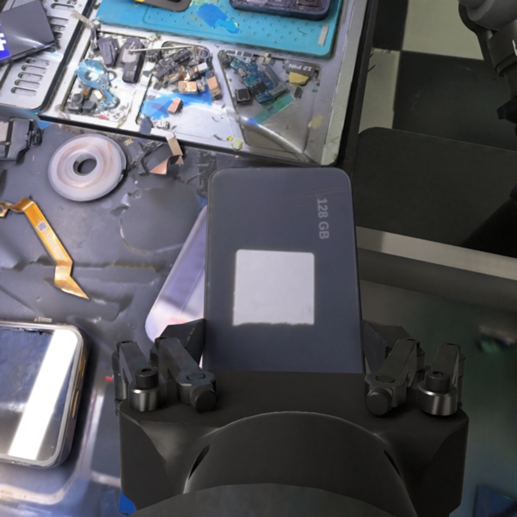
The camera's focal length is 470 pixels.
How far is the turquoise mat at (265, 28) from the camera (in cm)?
35.4
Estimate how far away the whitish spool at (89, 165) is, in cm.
31.7
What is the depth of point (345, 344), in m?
0.225
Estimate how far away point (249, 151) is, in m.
0.321
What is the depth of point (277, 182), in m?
0.248
